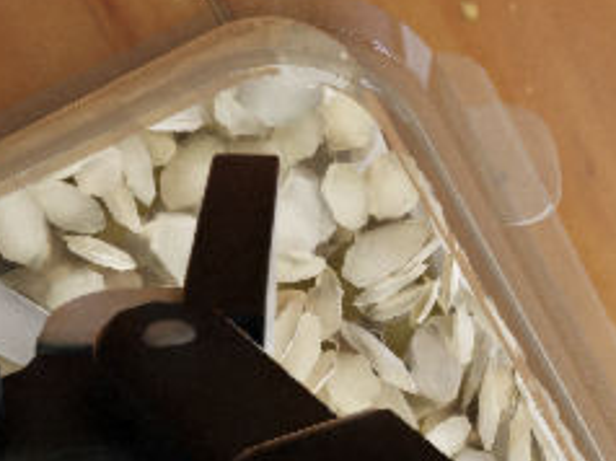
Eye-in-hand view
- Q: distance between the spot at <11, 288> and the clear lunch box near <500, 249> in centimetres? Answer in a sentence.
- distance from the spot at <11, 288> to the clear lunch box near <500, 249> is roughly 9.1 centimetres
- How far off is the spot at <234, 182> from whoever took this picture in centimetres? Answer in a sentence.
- In this image, the depth of the spot at <234, 182> is roughly 15.3 centimetres.
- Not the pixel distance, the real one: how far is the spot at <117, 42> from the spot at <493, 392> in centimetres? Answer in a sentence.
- The real-world distance between the spot at <117, 42> and the spot at <493, 392> is approximately 9.7 centimetres.
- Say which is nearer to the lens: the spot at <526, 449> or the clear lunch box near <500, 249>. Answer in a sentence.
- Between the spot at <526, 449> and the clear lunch box near <500, 249>, the one that comes first in depth is the clear lunch box near <500, 249>.
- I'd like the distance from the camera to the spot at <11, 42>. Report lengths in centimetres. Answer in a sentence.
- The photo places the spot at <11, 42> at a depth of 29.2 centimetres.
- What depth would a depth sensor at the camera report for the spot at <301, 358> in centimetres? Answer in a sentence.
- The range from the camera to the spot at <301, 358> is 27.4 centimetres.
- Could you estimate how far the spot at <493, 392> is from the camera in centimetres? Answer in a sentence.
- The camera sees the spot at <493, 392> at a depth of 28.4 centimetres.
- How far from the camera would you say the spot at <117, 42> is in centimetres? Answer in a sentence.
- From the lens, the spot at <117, 42> is about 29.2 centimetres away.
